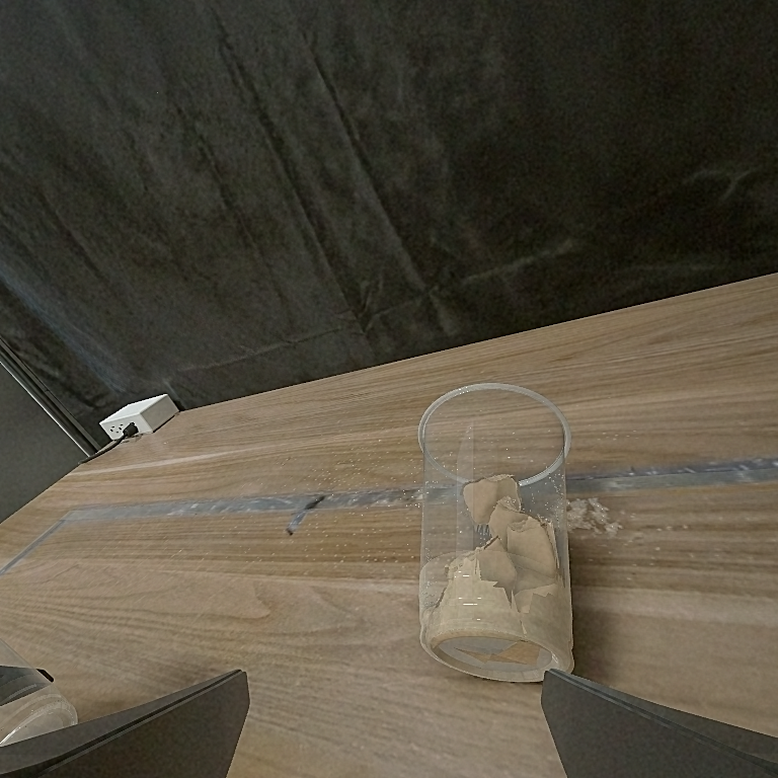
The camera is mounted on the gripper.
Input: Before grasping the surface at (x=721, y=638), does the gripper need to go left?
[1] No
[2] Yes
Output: [1]
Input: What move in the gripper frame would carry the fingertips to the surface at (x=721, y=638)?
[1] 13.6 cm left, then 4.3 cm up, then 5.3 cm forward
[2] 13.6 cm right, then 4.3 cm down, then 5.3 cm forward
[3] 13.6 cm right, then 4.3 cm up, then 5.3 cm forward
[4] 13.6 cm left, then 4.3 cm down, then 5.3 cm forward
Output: [2]
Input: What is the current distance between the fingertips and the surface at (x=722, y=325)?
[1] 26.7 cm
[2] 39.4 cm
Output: [2]
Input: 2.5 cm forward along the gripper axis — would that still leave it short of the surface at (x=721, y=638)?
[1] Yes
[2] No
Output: [1]
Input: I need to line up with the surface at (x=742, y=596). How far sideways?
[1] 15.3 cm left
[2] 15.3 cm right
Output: [2]
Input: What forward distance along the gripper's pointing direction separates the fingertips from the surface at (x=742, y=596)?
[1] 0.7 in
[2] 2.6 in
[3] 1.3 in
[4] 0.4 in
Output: [2]
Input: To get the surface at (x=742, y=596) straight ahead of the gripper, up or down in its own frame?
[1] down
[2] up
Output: [1]
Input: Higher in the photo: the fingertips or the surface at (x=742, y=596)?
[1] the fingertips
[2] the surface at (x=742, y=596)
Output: [2]
